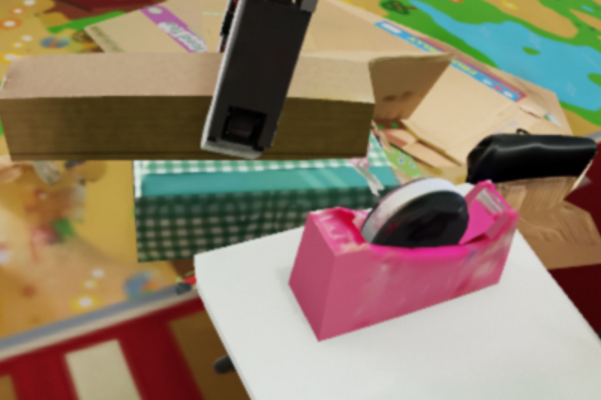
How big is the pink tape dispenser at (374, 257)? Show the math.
Real span: about 18.9 cm
Endpoints: (289, 284), (519, 213)
Span in the image = sqrt((519 - 289)^2 + (284 - 213)^2) = 241 px
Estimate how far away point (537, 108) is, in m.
1.163
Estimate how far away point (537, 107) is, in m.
1.168
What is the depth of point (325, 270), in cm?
38.9
